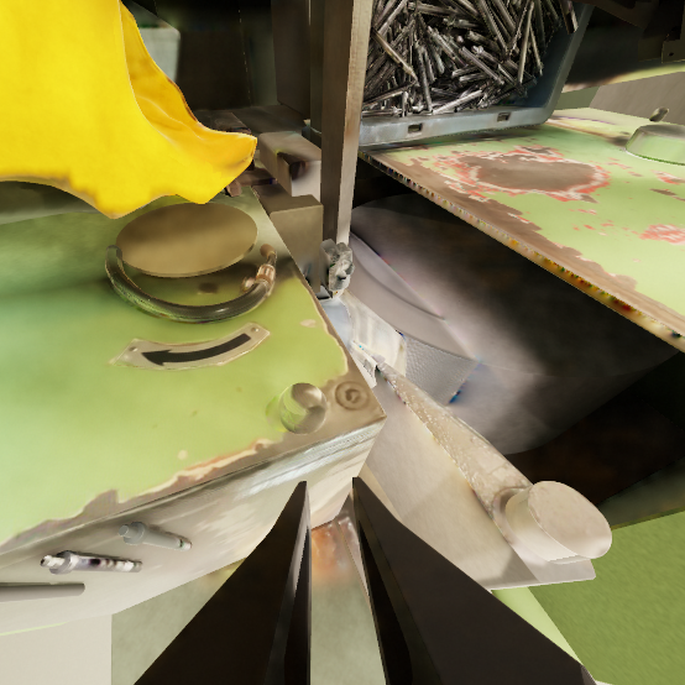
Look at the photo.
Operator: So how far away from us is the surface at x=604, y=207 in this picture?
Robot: approx. 28 centimeters
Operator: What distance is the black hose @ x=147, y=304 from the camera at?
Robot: approx. 16 centimeters
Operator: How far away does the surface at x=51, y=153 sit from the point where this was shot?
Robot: approx. 14 centimeters
